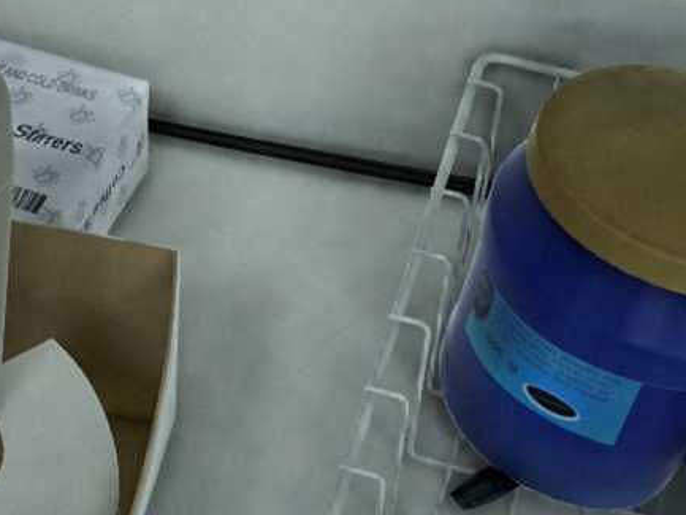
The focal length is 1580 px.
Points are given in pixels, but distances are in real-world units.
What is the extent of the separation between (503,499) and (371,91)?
0.261 m

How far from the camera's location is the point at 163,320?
0.732 metres

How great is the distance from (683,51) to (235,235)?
26.5 centimetres

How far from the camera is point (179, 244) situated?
88.0 cm

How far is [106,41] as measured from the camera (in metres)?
0.917

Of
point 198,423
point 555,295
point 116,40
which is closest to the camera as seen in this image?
point 555,295

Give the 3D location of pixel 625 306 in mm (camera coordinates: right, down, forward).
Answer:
(121, 21, 683)

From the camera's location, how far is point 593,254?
68.7 centimetres

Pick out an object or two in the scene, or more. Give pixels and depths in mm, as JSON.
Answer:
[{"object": "black power cord", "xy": [376, 170], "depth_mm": 928}]

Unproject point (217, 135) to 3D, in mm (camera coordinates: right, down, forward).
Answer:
(-74, -72, 935)

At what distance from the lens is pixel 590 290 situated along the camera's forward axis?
2.255 ft

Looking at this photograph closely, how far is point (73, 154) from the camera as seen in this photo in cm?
82.3

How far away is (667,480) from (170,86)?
0.371m

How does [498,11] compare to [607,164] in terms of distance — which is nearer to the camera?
[607,164]

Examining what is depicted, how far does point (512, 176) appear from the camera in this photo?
73.7 centimetres

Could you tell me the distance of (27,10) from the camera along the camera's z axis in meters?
0.911

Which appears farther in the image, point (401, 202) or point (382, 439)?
point (401, 202)

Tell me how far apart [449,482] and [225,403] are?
120 mm
